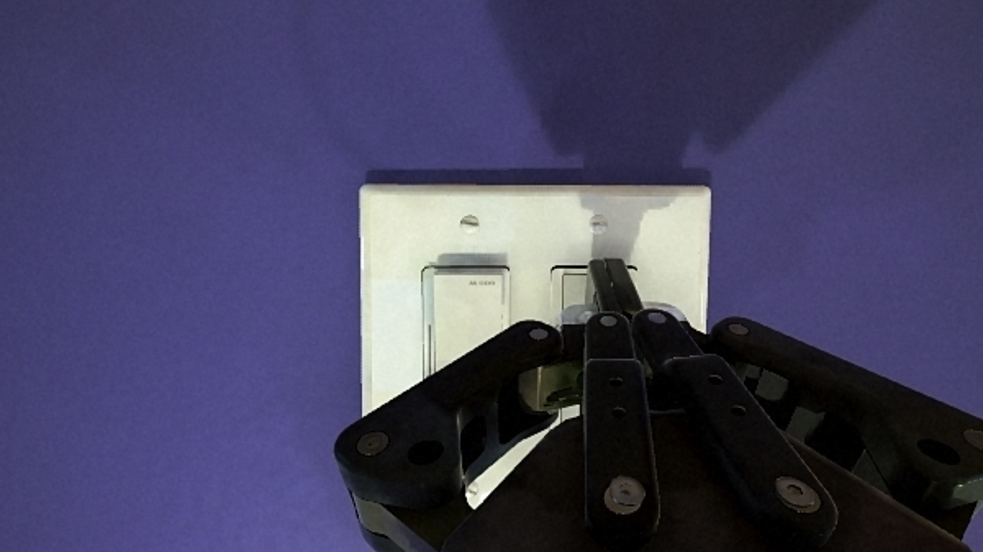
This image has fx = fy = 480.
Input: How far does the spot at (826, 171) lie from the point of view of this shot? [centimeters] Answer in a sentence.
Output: The distance from the camera to the spot at (826, 171) is 18 centimetres.
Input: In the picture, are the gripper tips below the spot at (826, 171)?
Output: Yes.
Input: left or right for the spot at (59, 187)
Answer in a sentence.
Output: To bring the tool in line with the spot at (59, 187), nudge it left.
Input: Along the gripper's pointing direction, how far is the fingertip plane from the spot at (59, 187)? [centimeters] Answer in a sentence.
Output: Looking down the gripper's axis, the fingertips are behind the spot at (59, 187) by 3 centimetres.
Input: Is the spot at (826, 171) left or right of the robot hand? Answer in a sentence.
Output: From the hand's current position, the spot at (826, 171) is to the right.
